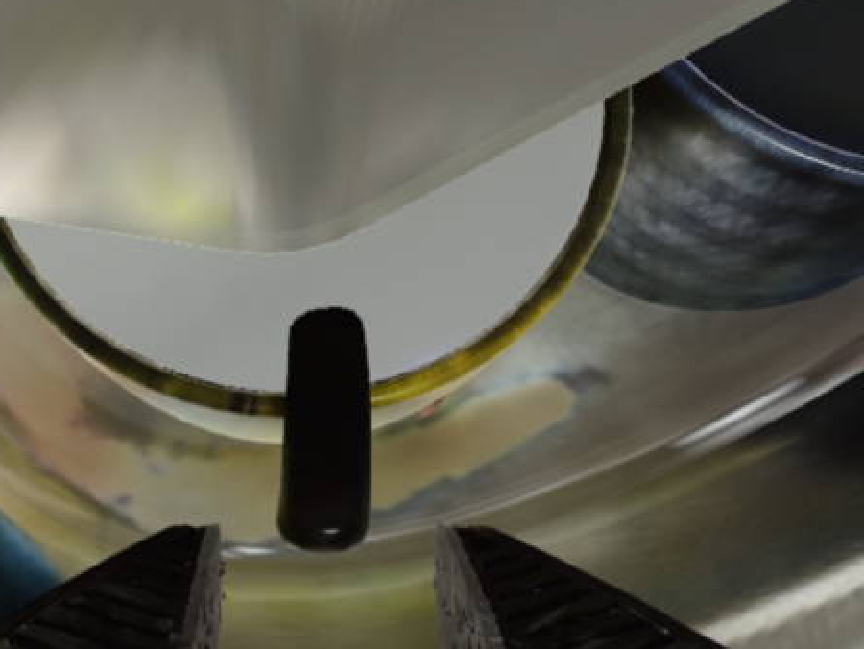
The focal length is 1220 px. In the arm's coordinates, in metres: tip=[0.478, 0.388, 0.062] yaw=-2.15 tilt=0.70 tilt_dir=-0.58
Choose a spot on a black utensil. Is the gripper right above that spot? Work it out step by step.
Black utensil: at (342, 507)
Where the gripper would land: (310, 583)
Offset right in the picture ≈ 0.001 m
Offset up in the picture ≈ 0.006 m
Picture right, in the arm's axes = (cos(yaw), sin(yaw)) = (cos(-2.15), sin(-2.15)) = (-0.547, -0.837)
Picture up, in the arm's axes = (-sin(yaw), cos(yaw)) = (0.837, -0.547)
Move = offset right · picture right + offset up · picture up = 0.001 · (-0.547, -0.837) + 0.006 · (0.837, -0.547) = (0.004, -0.004) m
Target = tip + move = (0.478, 0.388) + (0.004, -0.004) = (0.482, 0.384) m
Distance to move = √(0.004² + (-0.004)²) = 0.006 m
Lined up (within 0.02 m)? 0.006 < 0.02, so yes
